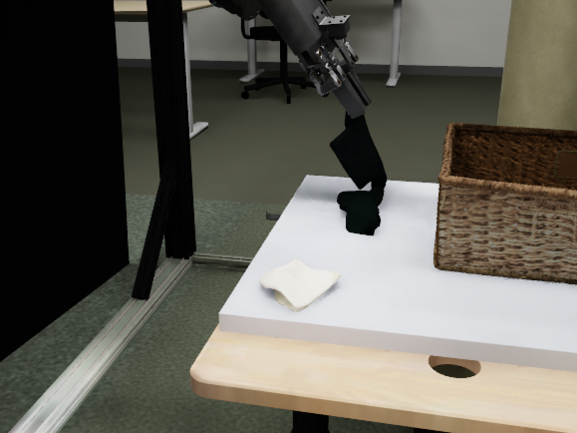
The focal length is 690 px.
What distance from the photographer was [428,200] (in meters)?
1.062

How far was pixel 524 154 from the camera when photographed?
987 mm

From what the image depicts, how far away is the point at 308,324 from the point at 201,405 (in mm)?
969

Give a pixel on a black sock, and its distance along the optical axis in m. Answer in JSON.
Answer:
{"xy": [357, 144], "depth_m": 1.008}

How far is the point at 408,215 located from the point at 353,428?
68.9cm

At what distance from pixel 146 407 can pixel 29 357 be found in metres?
0.410

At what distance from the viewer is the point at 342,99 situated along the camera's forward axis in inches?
38.24

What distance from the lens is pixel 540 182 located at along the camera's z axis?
0.997 m

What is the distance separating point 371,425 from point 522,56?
826 mm

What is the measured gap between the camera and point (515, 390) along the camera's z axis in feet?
2.056

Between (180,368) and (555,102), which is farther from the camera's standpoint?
(180,368)

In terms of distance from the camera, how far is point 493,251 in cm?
79.0

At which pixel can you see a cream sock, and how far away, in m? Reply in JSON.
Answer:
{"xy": [295, 276], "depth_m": 0.772}

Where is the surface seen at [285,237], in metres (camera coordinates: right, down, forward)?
(-0.004, 0.029, 0.915)

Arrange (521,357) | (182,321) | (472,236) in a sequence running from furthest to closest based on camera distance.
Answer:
1. (182,321)
2. (472,236)
3. (521,357)

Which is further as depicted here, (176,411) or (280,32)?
(176,411)

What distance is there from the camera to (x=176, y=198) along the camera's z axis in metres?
2.198

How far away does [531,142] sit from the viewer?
3.211ft

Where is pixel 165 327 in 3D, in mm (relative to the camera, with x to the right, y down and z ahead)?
(-345, 313, 1924)
